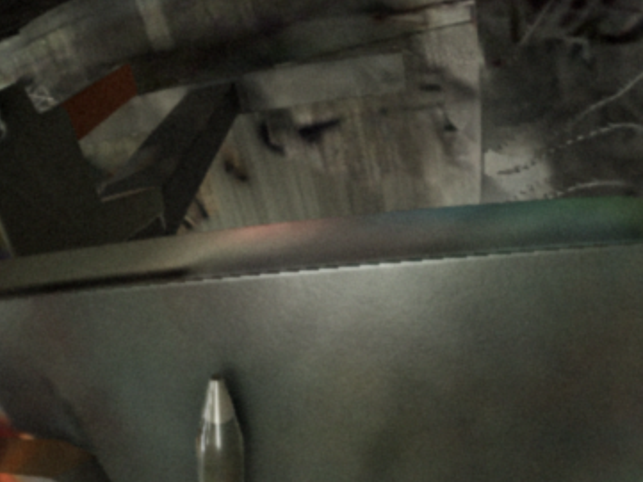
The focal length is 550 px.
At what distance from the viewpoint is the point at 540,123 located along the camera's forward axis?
98.4 cm

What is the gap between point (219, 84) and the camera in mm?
880

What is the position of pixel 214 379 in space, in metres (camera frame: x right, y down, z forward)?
(-0.020, 0.026, 0.100)

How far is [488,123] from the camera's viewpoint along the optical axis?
3.276 feet

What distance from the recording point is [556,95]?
0.953m

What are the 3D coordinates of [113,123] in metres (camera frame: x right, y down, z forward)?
(-0.362, -0.217, 0.919)

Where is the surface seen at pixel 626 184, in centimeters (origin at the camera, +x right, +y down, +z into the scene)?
(62.7, -12.9, 101.6)

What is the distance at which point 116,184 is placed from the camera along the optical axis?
54.5 centimetres

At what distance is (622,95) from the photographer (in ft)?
3.100

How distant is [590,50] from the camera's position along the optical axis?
915mm

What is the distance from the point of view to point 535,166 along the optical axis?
3.394 feet

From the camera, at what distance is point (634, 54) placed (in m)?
0.888
